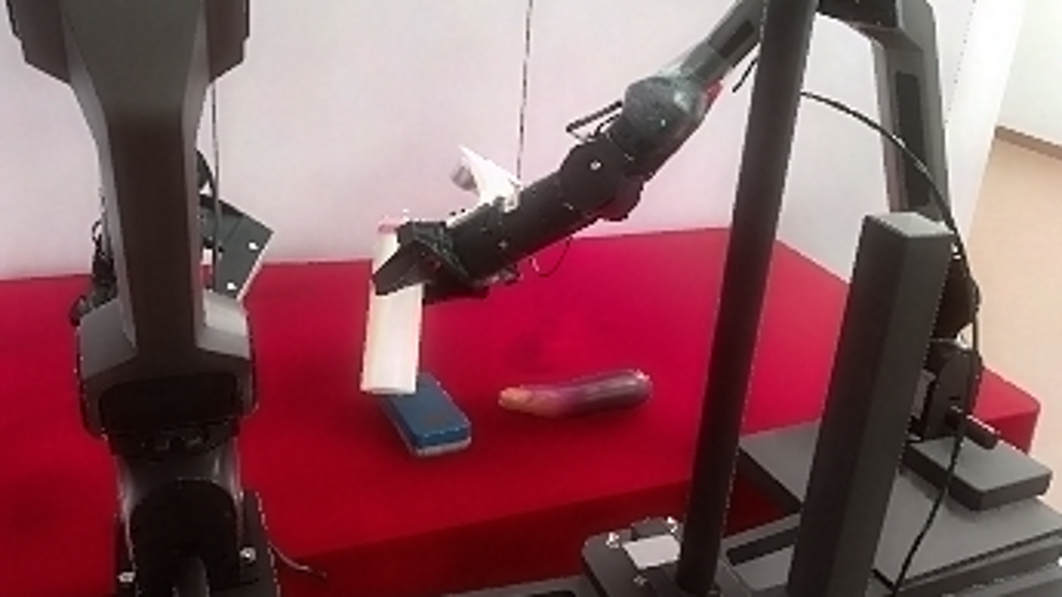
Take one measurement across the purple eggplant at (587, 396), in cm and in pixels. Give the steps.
Real size ~ 14.1 cm
Opposite edges: (514, 409), (652, 385)
Size in pixels = sqrt((652 - 514)**2 + (409 - 385)**2) = 140 px
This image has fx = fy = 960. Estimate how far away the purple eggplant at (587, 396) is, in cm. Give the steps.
Depth = focal length * real size / size in pixels = 960 * 14.1 / 140 = 96.7 cm
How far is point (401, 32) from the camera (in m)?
1.236
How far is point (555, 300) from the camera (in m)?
1.228
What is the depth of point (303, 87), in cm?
121.0
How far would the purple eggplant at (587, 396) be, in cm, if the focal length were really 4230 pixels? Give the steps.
Depth = focal length * real size / size in pixels = 4230 * 14.1 / 140 = 426.0 cm
